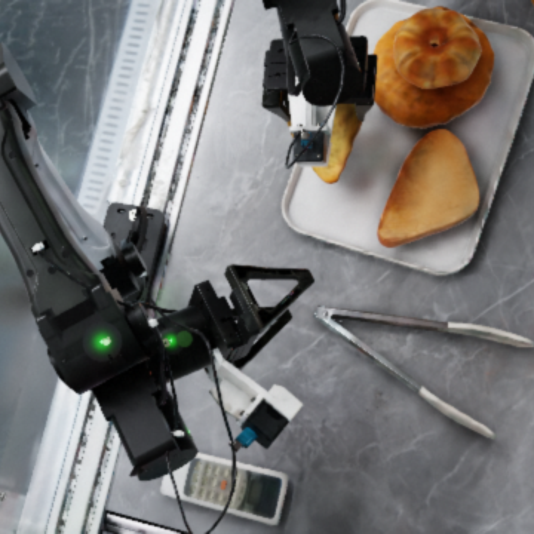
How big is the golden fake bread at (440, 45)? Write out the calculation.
True size: about 9.3 cm
Endpoints: (393, 56), (478, 38)
Size in pixels = sqrt((478 - 393)^2 + (56 - 38)^2) = 87 px
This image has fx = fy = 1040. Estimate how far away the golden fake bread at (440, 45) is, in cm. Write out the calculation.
Distance = focal length * true size / size in pixels = 1040 * 9.3 / 87 = 111.2 cm
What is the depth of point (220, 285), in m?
1.212
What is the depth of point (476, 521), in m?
1.079
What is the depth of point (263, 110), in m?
1.255
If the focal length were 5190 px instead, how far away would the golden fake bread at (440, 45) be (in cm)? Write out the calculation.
Distance = focal length * true size / size in pixels = 5190 * 9.3 / 87 = 554.8 cm
